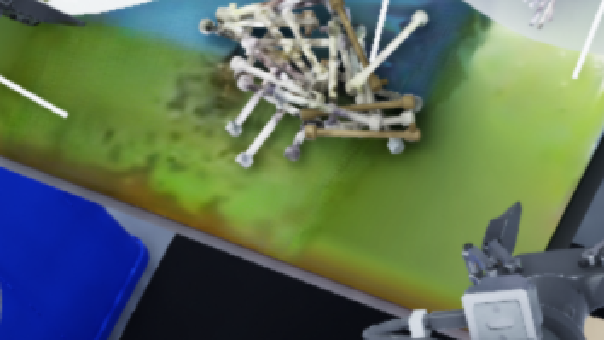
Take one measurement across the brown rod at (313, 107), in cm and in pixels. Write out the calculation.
Real size ≈ 8.3 cm
Endpoints: (274, 97), (382, 126)
Size in the image = √((382 - 274)² + (126 - 97)²) = 112 px
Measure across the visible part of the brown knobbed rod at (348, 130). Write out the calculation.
Real size ≈ 8.3 cm
Endpoints: (305, 130), (421, 132)
Size in the image = √((421 - 305)² + (132 - 130)²) = 116 px
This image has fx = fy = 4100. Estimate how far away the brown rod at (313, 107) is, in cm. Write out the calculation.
Depth = focal length · real size / size in the image = 4100 · 8.3 / 112 = 303.8 cm
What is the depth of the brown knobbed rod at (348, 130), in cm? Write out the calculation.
Depth = focal length · real size / size in the image = 4100 · 8.3 / 116 = 293.4 cm
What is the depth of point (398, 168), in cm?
293.8
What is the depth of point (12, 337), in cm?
380.3
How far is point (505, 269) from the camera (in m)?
2.631
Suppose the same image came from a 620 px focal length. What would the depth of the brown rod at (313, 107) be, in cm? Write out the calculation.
Depth = focal length · real size / size in the image = 620 · 8.3 / 112 = 45.9 cm
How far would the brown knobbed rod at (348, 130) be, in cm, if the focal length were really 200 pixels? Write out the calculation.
Depth = focal length · real size / size in the image = 200 · 8.3 / 116 = 14.3 cm
